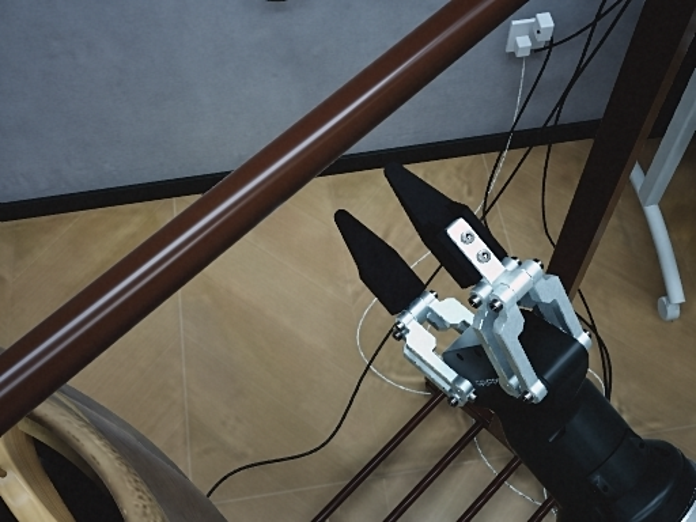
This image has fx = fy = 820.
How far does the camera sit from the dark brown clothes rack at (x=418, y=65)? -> Approx. 1.3 feet.
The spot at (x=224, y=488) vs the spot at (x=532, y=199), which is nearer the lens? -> The spot at (x=224, y=488).
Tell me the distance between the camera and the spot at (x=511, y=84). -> Approx. 6.3 feet.
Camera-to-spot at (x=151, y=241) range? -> Approx. 1.1 feet.
